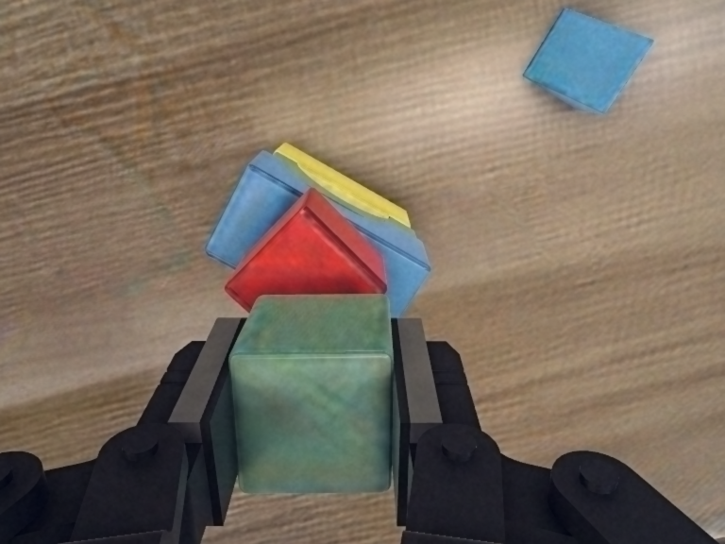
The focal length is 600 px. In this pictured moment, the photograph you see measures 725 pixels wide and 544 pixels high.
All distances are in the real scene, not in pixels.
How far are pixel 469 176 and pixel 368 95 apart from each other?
5.4cm

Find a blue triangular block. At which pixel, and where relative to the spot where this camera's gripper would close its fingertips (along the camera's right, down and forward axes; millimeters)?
[583, 63], offset (93, -100, 103)

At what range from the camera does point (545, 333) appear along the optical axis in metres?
0.28

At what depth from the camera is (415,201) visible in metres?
0.26

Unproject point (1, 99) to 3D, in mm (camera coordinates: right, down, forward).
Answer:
(-148, -71, 248)

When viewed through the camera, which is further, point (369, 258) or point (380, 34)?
point (380, 34)

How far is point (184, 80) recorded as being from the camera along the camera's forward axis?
246 millimetres

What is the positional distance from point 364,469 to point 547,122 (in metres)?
0.19

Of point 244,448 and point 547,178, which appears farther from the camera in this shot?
point 547,178

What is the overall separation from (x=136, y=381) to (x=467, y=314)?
0.16 metres

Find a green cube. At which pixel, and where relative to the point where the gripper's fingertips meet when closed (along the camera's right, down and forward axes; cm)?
(328,412), offset (0.3, 0.5, -1.7)

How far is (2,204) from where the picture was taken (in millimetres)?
262

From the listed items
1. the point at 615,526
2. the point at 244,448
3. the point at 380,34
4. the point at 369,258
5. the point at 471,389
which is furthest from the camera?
the point at 471,389

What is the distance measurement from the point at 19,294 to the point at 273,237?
0.19 meters

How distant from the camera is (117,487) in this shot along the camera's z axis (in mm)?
81

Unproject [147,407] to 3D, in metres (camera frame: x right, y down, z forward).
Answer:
(-0.037, 0.023, 0.104)

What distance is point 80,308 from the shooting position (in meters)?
0.28

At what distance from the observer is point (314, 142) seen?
0.834 feet

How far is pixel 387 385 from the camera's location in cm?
10.8
